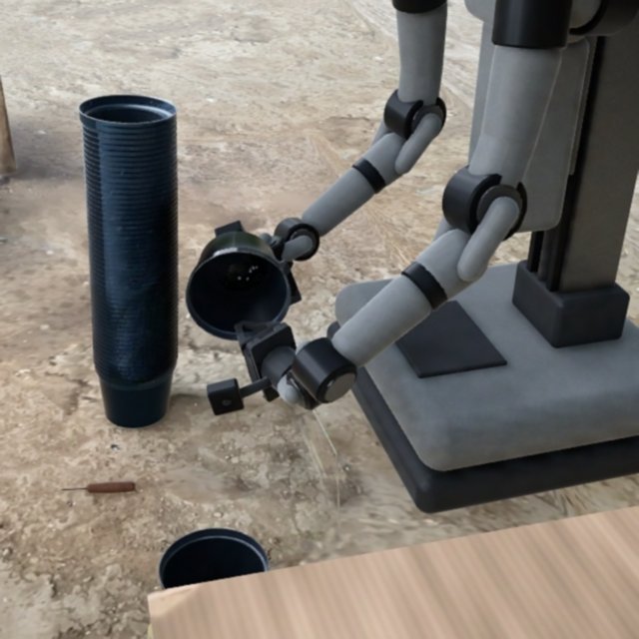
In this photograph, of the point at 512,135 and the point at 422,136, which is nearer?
the point at 512,135

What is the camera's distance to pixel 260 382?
129.5 centimetres

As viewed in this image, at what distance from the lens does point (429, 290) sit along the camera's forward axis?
1.168 metres

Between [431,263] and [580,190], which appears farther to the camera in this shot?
[580,190]

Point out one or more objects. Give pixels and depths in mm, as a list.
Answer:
- black plastic pot (231, 277): 1428 mm

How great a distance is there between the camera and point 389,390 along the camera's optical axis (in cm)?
150.5

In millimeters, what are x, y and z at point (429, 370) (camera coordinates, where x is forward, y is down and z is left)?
(1486, 79, -169)

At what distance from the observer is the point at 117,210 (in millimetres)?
1476

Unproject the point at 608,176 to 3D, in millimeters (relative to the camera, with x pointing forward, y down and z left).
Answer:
(1450, -214, -432)

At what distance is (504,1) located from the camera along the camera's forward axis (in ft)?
3.625

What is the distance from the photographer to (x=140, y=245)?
1506 mm

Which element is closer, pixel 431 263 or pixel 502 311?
pixel 431 263

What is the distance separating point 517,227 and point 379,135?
19.92 inches

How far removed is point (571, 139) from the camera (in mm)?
1360

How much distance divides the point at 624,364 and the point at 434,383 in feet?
1.023

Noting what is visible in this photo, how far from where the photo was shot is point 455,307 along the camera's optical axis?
5.425 feet

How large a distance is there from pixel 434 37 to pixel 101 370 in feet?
2.515

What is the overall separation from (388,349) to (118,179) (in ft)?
1.633
